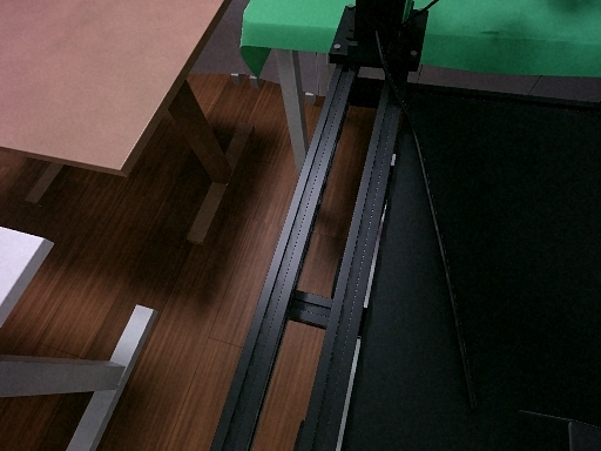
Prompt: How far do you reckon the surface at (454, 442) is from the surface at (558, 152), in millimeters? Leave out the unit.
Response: 348

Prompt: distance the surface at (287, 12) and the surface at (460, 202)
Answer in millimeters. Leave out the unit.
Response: 464

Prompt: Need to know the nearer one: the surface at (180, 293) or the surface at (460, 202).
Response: surface at (460, 202)

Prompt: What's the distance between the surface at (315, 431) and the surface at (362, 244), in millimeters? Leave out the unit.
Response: 177

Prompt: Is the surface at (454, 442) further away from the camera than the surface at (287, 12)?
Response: no

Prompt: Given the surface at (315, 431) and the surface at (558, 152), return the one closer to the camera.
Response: surface at (315, 431)

